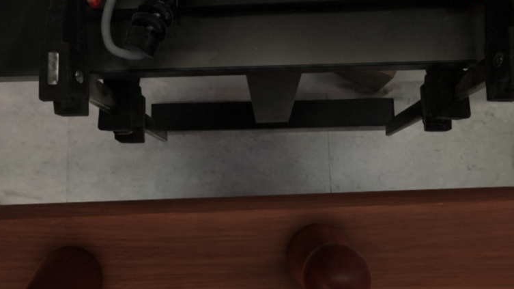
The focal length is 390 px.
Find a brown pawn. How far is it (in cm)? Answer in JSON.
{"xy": [315, 244], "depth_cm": 20.7}
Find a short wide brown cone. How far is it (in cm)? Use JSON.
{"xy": [59, 287], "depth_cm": 20.3}
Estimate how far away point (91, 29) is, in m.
0.263
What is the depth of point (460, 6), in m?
0.265
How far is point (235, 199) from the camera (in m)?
0.245
